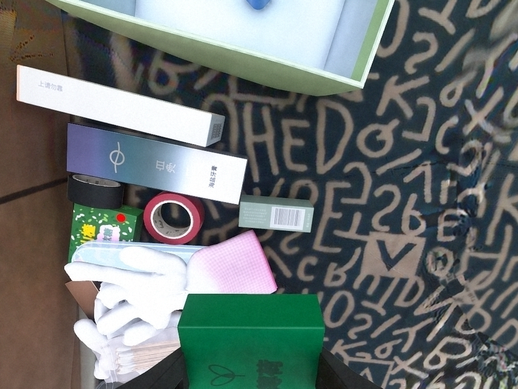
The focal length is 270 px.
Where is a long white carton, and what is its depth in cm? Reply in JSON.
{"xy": [203, 126], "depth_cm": 15.7}
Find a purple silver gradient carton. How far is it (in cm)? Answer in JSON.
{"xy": [217, 174], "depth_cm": 21.0}
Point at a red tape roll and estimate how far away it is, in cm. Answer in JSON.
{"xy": [171, 235], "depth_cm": 22.7}
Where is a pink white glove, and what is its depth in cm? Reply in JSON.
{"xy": [154, 298], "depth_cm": 21.3}
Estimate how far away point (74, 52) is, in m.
0.206
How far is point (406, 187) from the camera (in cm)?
23.3
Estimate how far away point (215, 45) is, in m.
0.126
